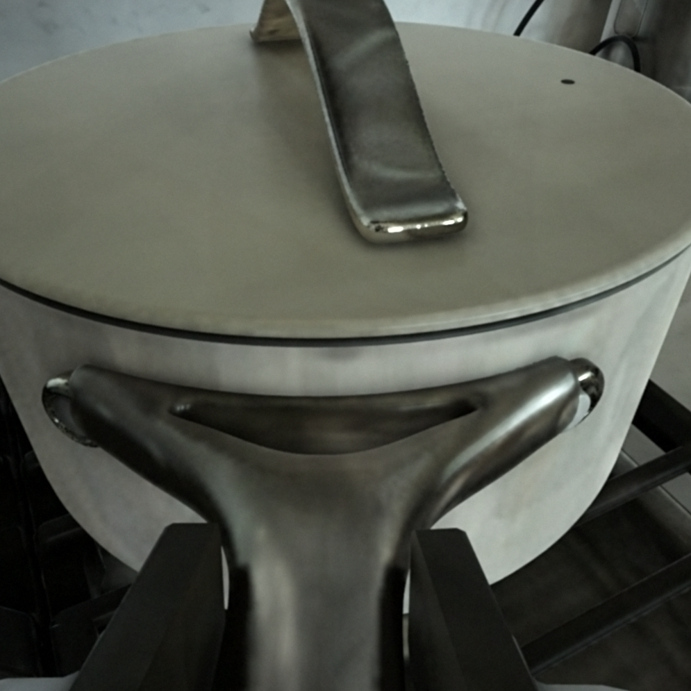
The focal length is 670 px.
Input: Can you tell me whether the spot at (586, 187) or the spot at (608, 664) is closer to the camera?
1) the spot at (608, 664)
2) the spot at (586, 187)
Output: 2) the spot at (586, 187)
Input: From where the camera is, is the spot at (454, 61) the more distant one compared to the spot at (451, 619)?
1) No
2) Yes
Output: 2) Yes
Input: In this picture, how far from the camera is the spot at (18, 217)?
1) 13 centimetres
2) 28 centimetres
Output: 1) 13 centimetres
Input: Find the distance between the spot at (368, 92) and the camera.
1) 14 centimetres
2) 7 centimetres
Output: 1) 14 centimetres
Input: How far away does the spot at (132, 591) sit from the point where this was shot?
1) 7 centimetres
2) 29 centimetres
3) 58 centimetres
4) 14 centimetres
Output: 1) 7 centimetres
